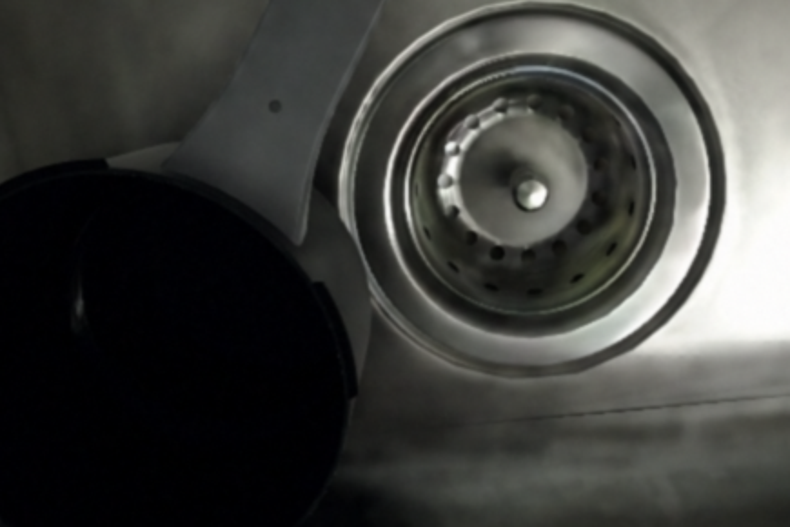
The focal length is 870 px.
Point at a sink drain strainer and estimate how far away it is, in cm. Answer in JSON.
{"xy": [531, 164], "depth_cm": 30.3}
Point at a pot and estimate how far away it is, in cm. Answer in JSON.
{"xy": [164, 397], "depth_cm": 30.5}
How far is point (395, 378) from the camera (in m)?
0.299
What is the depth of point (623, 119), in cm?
26.9
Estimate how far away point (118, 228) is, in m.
0.286
